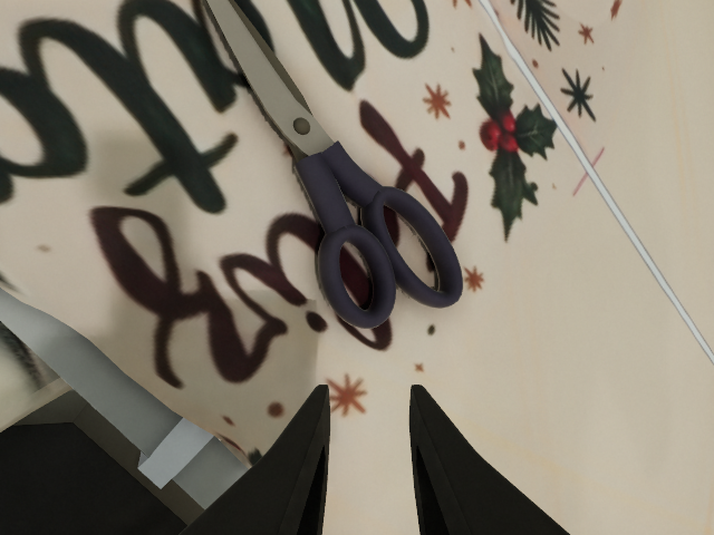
camera to the purple handled scissors at (327, 157) distance pls
In cm, please. About 17.6 cm
Which one is closer up, the point at (555, 380) or the point at (156, 37)? The point at (156, 37)
Camera-to-point at (250, 67) range in cm? About 16.8 cm
The point at (370, 474) and the point at (18, 519): which is further from the camera? The point at (18, 519)
